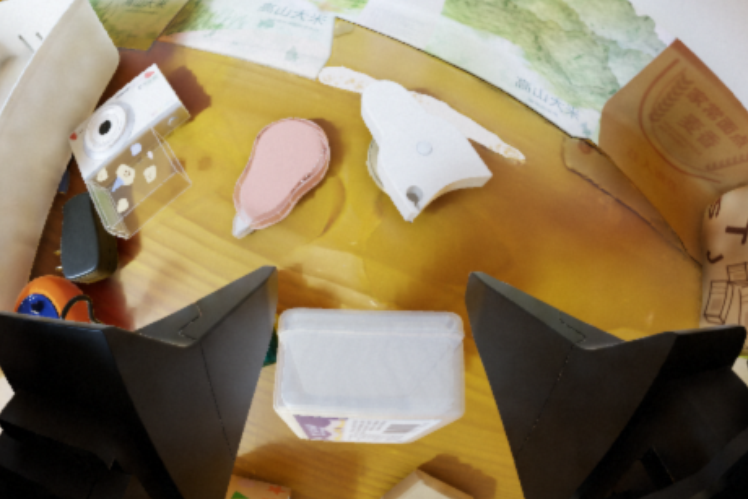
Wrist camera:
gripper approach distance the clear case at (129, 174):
11 cm
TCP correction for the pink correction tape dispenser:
left 5 cm, up 1 cm
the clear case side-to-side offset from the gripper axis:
left 15 cm
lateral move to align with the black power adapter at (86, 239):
left 18 cm
